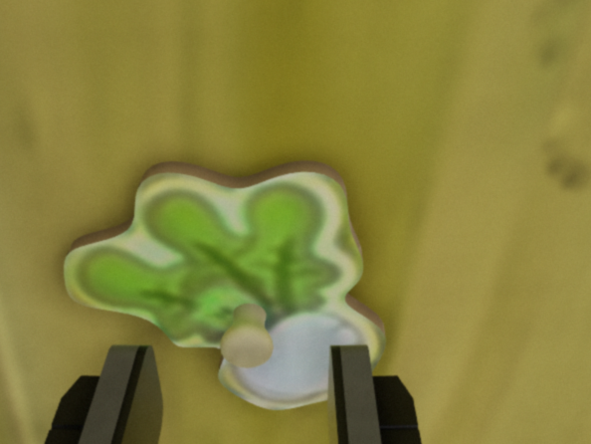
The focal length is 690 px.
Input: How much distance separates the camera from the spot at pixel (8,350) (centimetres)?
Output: 16.1
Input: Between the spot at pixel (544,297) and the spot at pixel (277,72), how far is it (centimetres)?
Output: 7.8
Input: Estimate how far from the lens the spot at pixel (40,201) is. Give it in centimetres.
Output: 13.5
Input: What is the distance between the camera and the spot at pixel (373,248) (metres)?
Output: 0.141
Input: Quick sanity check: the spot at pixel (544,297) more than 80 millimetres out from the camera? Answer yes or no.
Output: Yes
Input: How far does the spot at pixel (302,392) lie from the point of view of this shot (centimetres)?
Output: 16.2
